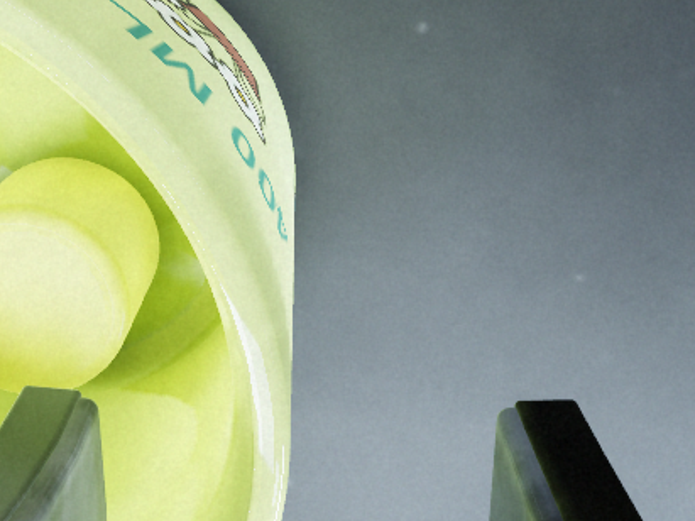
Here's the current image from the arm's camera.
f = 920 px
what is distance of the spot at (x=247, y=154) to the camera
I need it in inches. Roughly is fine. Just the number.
4
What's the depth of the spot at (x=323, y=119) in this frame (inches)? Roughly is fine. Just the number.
6
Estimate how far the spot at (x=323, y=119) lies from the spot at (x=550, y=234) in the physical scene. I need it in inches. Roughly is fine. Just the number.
2
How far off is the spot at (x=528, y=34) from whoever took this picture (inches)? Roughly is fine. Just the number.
6
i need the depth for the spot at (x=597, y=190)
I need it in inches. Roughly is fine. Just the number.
7
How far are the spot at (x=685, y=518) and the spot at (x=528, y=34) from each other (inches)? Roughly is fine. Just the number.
4
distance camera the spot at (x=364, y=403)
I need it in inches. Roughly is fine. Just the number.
7
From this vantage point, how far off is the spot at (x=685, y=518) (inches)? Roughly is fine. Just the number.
8
